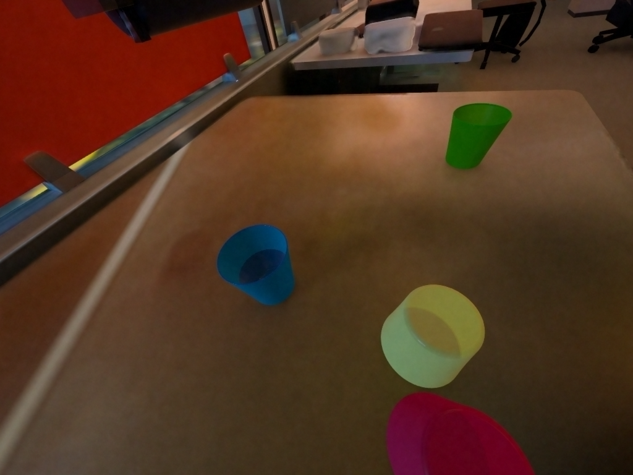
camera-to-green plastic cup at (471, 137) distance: 34.1 centimetres
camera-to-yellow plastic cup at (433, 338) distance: 16.0 centimetres
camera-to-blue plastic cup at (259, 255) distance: 28.5 centimetres
